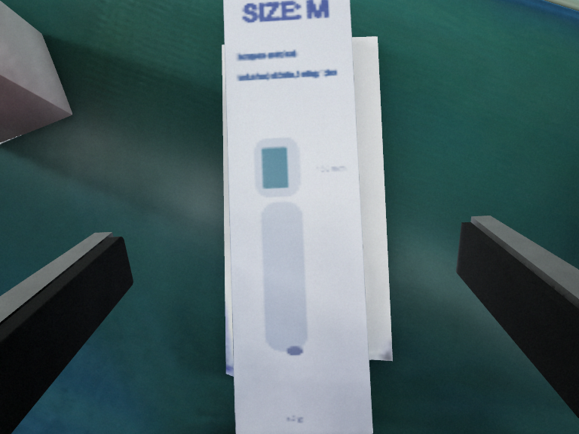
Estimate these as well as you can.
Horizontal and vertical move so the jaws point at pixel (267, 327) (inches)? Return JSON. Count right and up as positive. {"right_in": -0.4, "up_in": -1.9}
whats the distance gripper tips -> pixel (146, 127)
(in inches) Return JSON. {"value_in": 5.7}
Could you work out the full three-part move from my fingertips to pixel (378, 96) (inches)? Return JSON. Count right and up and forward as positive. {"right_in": 1.7, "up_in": 1.2, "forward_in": 4.8}
